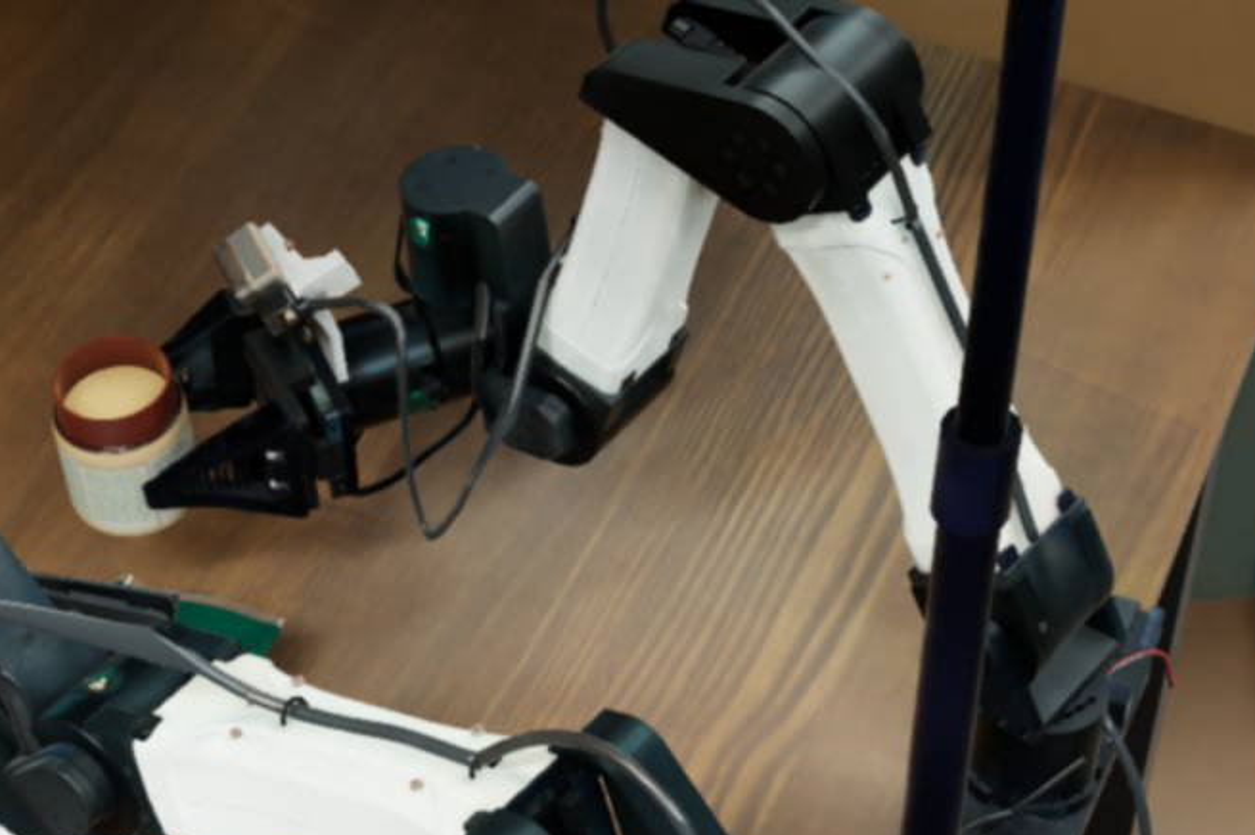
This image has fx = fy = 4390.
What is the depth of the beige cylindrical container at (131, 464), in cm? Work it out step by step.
Physical span ≈ 10.0 cm
Edge pixels: (100, 339), (149, 534)
Span in pixels = sqrt((149 - 100)^2 + (534 - 339)^2) = 201 px
Distance from the camera = focal length * physical span / span in pixels = 4390 * 10.0 / 201 = 218.4 cm
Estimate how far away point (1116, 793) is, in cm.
274.0
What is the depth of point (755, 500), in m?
2.307
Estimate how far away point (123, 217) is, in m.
2.463
